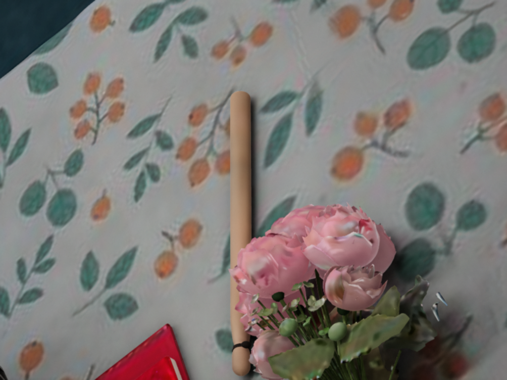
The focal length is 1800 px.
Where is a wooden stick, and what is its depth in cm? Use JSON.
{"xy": [240, 193], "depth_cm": 131.5}
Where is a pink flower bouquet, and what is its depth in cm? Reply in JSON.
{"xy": [354, 250], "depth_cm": 115.5}
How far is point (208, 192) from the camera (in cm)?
135.7
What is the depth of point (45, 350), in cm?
139.1
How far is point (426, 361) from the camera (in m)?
1.165
